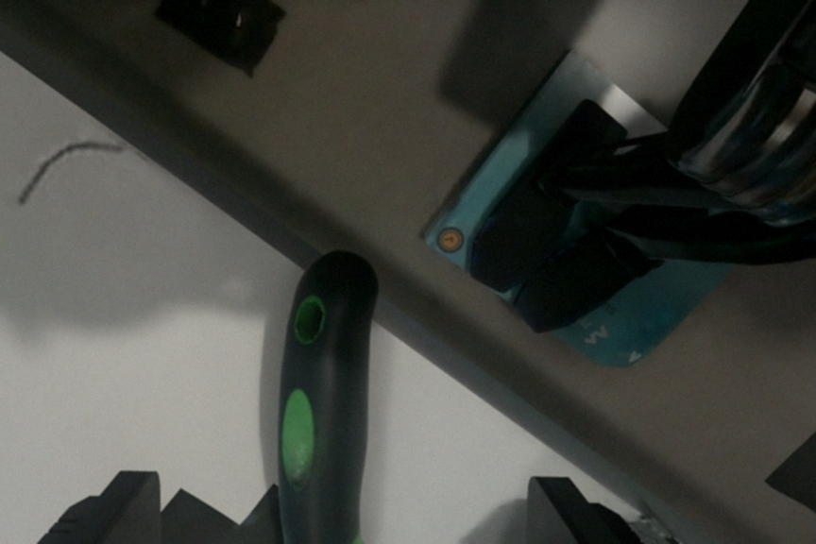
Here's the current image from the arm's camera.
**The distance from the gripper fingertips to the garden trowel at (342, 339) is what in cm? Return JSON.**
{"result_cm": 8.6}

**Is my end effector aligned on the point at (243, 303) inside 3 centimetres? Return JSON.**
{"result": false}

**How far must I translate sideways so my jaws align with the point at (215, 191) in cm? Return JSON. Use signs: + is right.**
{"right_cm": -4.6}

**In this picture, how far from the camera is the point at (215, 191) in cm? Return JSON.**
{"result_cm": 26.2}

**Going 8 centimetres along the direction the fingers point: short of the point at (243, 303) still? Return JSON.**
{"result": true}

